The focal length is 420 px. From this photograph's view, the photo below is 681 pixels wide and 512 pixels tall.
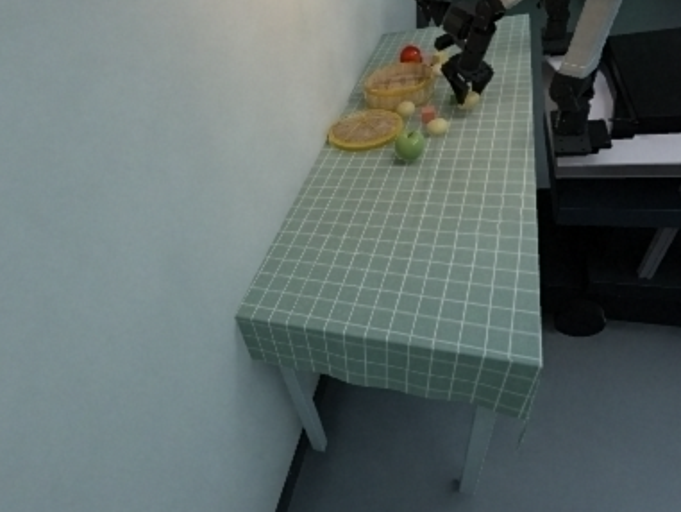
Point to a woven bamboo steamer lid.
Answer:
(388,126)

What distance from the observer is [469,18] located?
1.125 m

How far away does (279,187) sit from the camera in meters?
1.017

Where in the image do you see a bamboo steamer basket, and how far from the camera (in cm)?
(385, 79), 152.0 cm

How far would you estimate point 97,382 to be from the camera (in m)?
0.496

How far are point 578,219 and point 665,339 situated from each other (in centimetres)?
62.3

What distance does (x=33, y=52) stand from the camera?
0.392 metres

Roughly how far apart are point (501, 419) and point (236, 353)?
94.6cm

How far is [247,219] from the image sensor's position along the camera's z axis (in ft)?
2.854

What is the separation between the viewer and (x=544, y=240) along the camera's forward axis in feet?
5.560

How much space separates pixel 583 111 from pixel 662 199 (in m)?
0.366

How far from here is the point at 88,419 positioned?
0.485 m

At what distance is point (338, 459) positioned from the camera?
4.397 ft

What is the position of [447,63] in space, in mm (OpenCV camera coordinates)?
(250, -505, 1223)

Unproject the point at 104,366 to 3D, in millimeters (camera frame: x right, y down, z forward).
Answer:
(-329, 152, 507)
